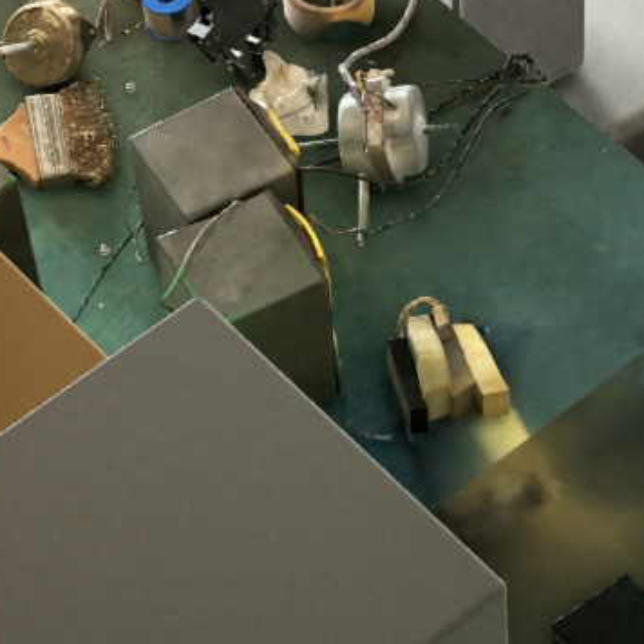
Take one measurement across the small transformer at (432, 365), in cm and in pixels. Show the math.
Physical span ≈ 8.5 cm
Edges: (392, 379), (488, 347)
Span in the image = √((488 − 392)² + (379 − 347)²) = 101 px
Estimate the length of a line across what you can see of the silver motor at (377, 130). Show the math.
Physical span ≈ 9.3 cm
Edges: (338, 105), (426, 162)
Span in the image = √((426 − 338)² + (162 − 105)²) = 105 px
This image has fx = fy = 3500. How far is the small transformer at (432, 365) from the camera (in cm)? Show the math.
Depth = focal length × physical span / span in the image = 3500 × 8.5 / 101 = 294.6 cm
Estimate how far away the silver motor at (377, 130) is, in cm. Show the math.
Depth = focal length × physical span / span in the image = 3500 × 9.3 / 105 = 310.0 cm
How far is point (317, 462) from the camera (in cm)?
162.8
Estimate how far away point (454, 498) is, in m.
2.90
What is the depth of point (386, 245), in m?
3.06
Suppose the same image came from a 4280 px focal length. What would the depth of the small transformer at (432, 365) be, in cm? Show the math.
Depth = focal length × physical span / span in the image = 4280 × 8.5 / 101 = 360.2 cm
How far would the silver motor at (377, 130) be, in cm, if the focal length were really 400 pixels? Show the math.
Depth = focal length × physical span / span in the image = 400 × 9.3 / 105 = 35.4 cm
